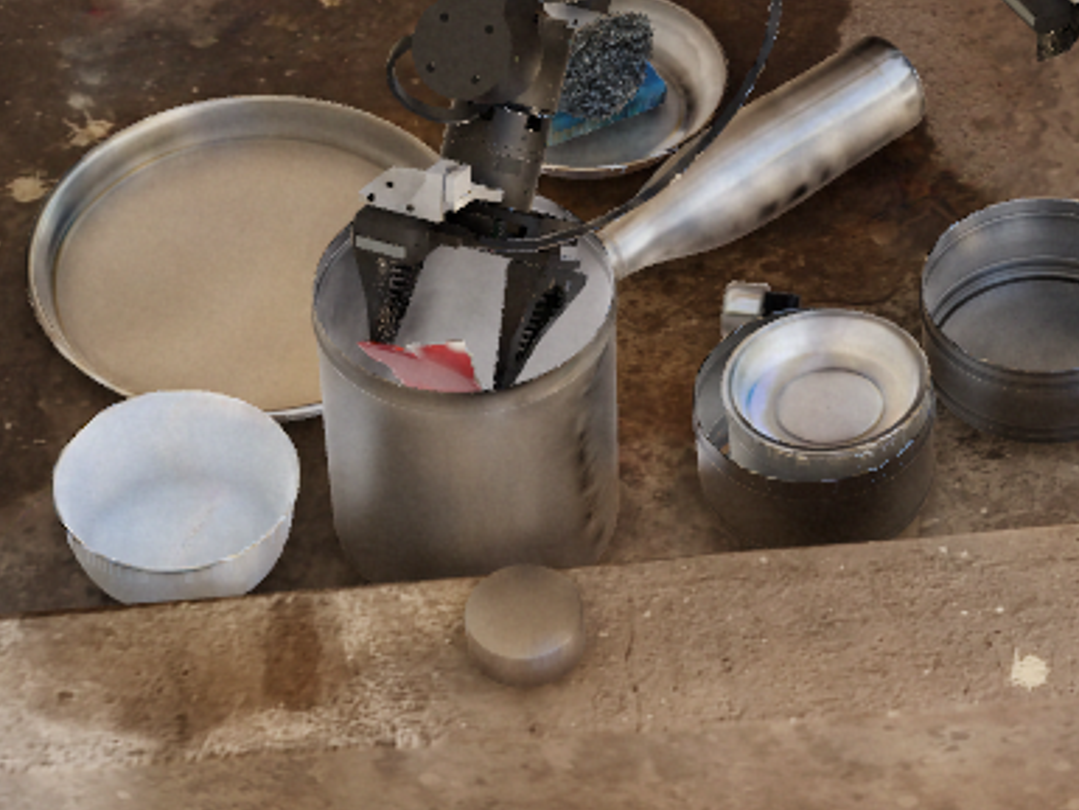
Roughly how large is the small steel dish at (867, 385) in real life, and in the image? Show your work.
Physical span: about 12.0 cm
Opposite edges: (726, 408), (925, 358)
Span in pixels = sqrt((925 - 726)^2 + (408 - 358)^2) = 205 px
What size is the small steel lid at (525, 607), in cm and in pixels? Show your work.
Physical span: about 7.0 cm
Opposite edges: (525, 564), (525, 688)
Span in pixels = 688 - 564 = 124 px
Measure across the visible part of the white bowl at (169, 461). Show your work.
Physical span: about 14.3 cm
Opposite edges: (50, 496), (296, 496)
Span in pixels = 296 - 50 = 246 px
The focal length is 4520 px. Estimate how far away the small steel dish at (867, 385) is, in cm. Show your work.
Depth = focal length * physical span / span in pixels = 4520 * 12.0 / 205 = 264.6 cm
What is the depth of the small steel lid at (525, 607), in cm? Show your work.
Depth = focal length * physical span / span in pixels = 4520 * 7.0 / 124 = 255.2 cm
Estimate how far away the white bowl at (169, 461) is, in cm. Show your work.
Depth = focal length * physical span / span in pixels = 4520 * 14.3 / 246 = 262.7 cm
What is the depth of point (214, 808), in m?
2.485
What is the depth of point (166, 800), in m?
2.477
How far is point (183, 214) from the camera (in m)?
2.851
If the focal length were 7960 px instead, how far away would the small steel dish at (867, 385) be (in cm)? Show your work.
Depth = focal length * physical span / span in pixels = 7960 * 12.0 / 205 = 466.0 cm
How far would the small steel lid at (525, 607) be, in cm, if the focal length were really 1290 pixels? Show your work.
Depth = focal length * physical span / span in pixels = 1290 * 7.0 / 124 = 72.8 cm
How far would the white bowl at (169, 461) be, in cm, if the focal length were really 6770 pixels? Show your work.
Depth = focal length * physical span / span in pixels = 6770 * 14.3 / 246 = 393.5 cm
